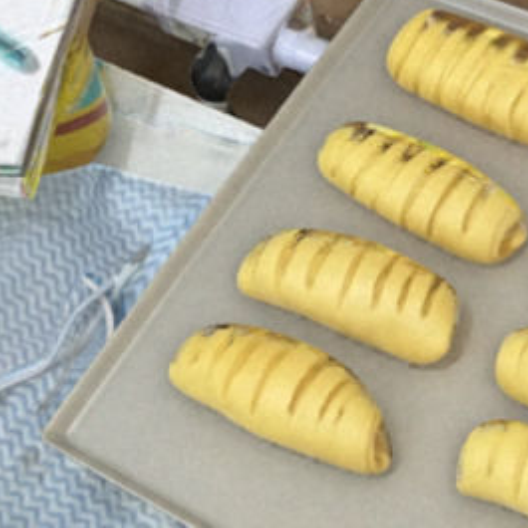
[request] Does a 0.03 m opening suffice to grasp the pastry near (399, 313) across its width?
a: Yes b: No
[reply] b: No
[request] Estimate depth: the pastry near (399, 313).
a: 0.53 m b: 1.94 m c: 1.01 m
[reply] c: 1.01 m
